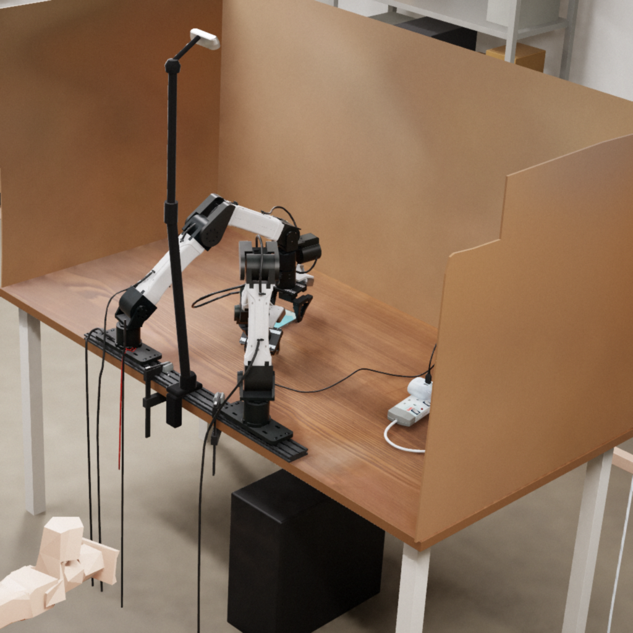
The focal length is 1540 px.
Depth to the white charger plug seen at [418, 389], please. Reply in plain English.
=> Looks like 3.81m.
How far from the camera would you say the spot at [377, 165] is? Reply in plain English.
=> 4.24m.
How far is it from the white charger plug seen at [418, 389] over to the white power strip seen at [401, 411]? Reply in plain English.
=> About 0.09m.
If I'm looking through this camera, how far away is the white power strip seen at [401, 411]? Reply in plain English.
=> About 3.76m from the camera.
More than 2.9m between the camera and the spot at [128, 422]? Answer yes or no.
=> yes
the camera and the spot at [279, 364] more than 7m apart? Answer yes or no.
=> no
